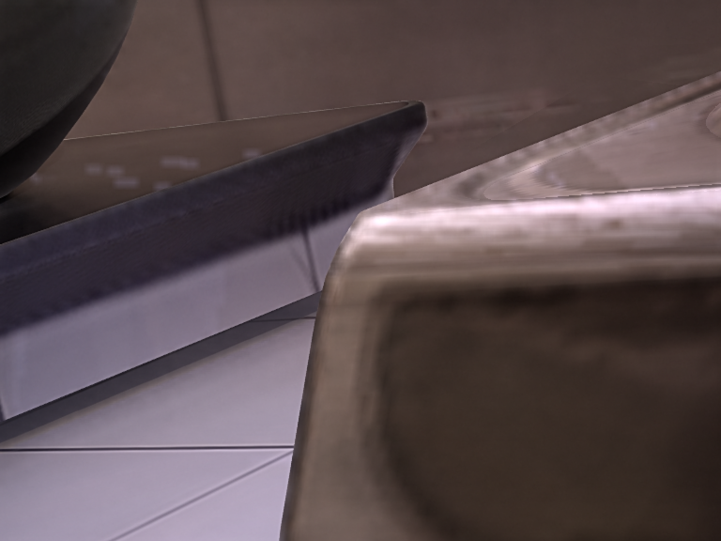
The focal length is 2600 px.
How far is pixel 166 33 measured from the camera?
111.4 cm

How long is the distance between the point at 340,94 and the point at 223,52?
2.47 inches

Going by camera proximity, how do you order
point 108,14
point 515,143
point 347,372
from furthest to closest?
point 515,143 → point 108,14 → point 347,372

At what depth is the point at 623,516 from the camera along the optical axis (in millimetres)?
467

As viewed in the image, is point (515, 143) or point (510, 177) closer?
point (510, 177)

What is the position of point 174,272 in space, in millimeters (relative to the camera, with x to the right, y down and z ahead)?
(-62, 1, 857)

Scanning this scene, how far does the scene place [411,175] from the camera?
3.452 feet

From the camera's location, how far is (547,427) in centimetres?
48.3

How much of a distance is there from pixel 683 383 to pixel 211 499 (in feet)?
0.808

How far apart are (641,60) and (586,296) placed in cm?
49.5

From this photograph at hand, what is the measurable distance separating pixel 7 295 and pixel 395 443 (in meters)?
0.311

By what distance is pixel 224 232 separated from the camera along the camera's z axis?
872 millimetres

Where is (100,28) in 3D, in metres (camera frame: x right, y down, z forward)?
(-0.086, -0.080, 0.862)

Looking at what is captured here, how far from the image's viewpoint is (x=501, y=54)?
1.009m

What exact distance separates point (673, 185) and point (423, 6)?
0.523 m

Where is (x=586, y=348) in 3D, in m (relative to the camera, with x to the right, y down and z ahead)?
(0.042, 0.015, 0.483)

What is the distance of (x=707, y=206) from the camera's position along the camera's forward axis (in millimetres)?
482

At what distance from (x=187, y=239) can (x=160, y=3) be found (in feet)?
0.913

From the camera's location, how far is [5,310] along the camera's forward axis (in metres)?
0.797

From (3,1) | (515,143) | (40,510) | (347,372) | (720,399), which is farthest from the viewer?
(515,143)

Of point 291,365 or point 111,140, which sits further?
point 111,140

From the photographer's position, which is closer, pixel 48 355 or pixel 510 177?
pixel 510 177

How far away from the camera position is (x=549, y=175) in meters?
0.558
